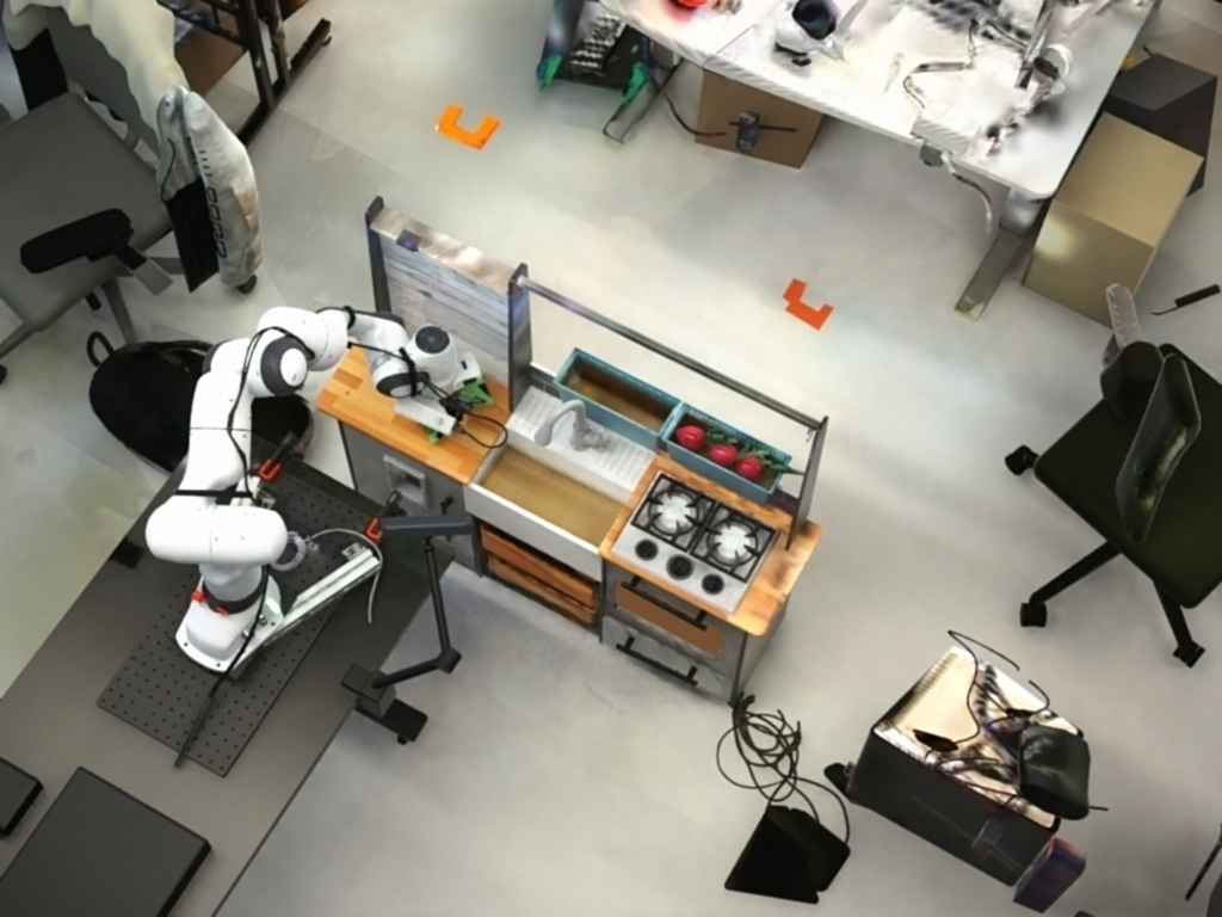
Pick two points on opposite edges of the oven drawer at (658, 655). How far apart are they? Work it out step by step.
Real size: about 33.3 cm
Endpoints: (602, 627), (731, 692)
Size in the image = sqrt((731 - 602)^2 + (692 - 627)^2) = 144 px
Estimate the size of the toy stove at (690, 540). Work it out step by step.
Real size: about 29.7 cm
Endpoints: (634, 511), (757, 575)
Size in the image = sqrt((757 - 634)^2 + (575 - 511)^2) = 139 px
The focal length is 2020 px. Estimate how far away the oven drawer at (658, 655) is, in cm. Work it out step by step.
Distance from the camera = focal length * real size / size in the image = 2020 * 33.3 / 144 = 467.1 cm
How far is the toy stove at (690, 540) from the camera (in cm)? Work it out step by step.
Distance from the camera = focal length * real size / size in the image = 2020 * 29.7 / 139 = 431.6 cm
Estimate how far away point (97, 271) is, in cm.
469.1
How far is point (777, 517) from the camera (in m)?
4.361
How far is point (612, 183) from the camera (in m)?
5.404
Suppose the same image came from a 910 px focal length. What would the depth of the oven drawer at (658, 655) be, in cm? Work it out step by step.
Distance from the camera = focal length * real size / size in the image = 910 * 33.3 / 144 = 210.4 cm
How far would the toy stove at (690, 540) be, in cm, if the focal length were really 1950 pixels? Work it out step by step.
Distance from the camera = focal length * real size / size in the image = 1950 * 29.7 / 139 = 416.7 cm
